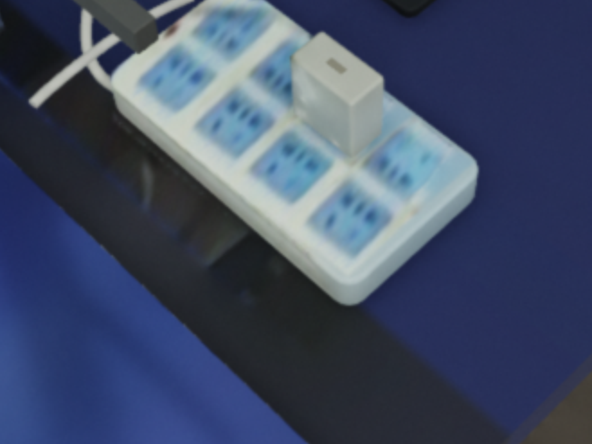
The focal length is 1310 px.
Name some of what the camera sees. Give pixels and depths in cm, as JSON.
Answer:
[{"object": "white power strip", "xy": [225, 105], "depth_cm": 79.3}]

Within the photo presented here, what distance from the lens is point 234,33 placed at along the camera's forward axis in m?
0.822

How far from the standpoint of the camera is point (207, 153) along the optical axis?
0.776 metres

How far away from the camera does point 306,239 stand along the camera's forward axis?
74.3 centimetres

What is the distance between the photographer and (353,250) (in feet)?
2.423

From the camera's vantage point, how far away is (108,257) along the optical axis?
751 mm

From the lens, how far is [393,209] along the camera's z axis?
2.465 feet

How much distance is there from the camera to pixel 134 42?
0.537 metres
